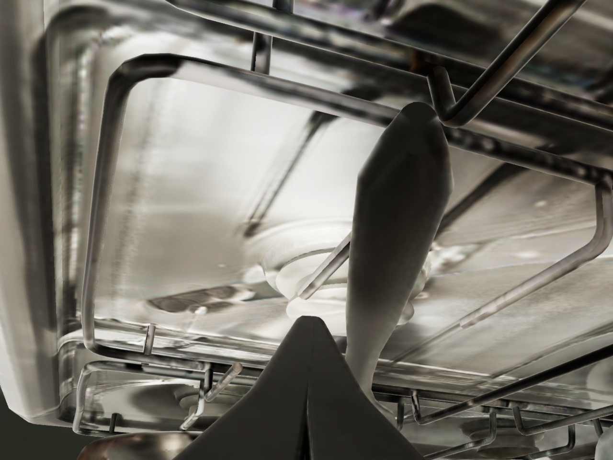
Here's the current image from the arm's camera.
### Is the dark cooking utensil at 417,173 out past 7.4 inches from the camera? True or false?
false

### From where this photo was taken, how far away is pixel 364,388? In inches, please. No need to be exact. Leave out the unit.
9

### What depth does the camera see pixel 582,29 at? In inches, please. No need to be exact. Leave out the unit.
6

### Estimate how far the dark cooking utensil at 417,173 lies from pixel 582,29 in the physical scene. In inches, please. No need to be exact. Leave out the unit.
3

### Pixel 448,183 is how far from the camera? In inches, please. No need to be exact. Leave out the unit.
5

